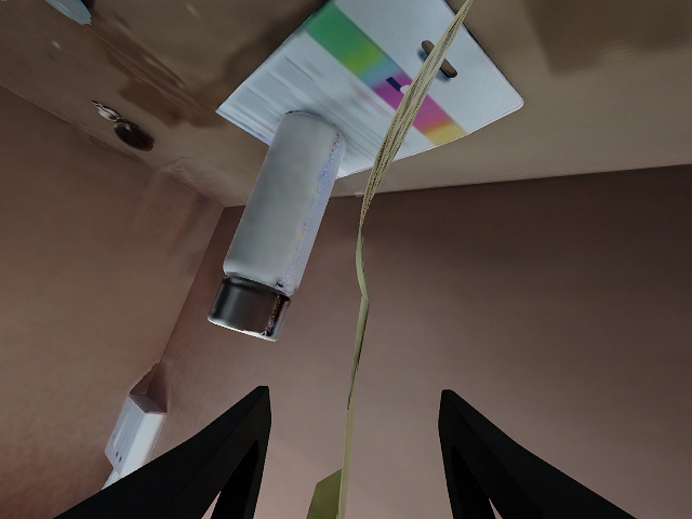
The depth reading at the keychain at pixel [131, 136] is 46.2 cm.
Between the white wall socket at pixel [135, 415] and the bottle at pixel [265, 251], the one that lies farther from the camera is the white wall socket.
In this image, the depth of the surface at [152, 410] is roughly 54.4 cm.
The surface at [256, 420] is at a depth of 9.7 cm.
